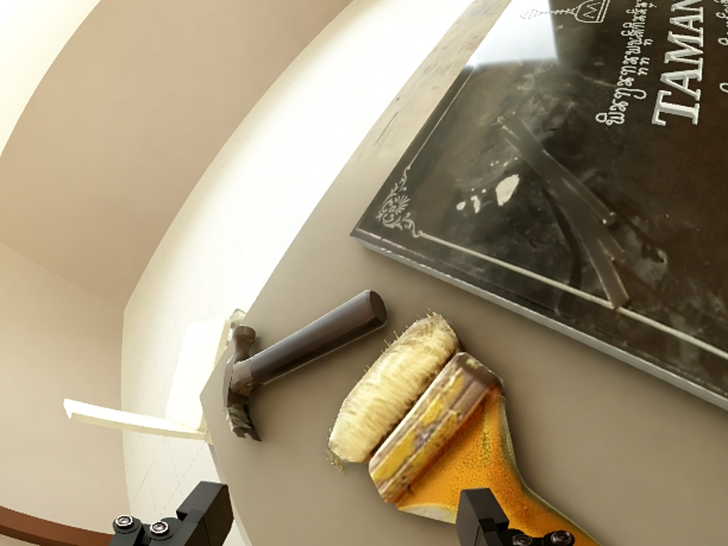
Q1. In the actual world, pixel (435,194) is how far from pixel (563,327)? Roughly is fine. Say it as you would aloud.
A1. fourteen centimetres

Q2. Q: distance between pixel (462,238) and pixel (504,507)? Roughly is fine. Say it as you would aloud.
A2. sixteen centimetres

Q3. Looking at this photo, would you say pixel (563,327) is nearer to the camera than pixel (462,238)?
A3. yes

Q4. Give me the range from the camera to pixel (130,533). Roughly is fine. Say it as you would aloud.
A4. six centimetres

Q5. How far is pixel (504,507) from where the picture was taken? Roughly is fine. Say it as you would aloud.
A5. fourteen centimetres

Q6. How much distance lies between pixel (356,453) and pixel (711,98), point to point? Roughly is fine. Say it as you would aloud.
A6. thirty-three centimetres

